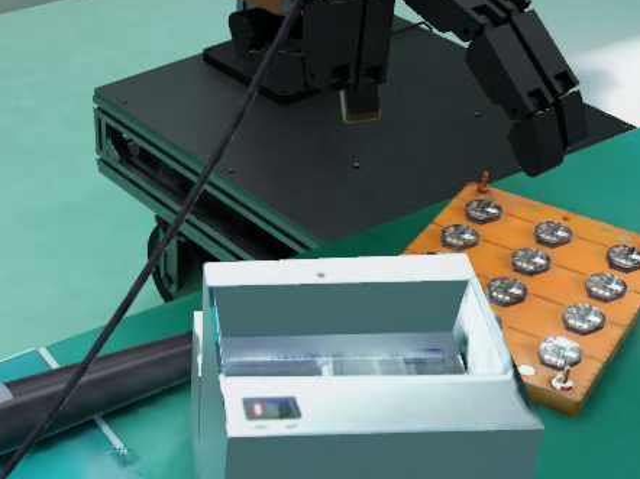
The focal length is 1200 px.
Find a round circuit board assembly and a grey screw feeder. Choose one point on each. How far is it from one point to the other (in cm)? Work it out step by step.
Round circuit board assembly: pixel (552, 350), depth ≈ 70.8 cm
Grey screw feeder: pixel (342, 444), depth ≈ 45.4 cm
Difference across the image ≈ 15.5 cm
Depth difference = 70.8 - 45.4 = 25.4 cm
Total distance = √(difference across the image² + depth difference²) = √(15.5² + 25.4²) = 29.8 cm
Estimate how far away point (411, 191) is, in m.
1.51
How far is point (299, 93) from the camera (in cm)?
168.8
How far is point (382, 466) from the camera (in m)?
0.46
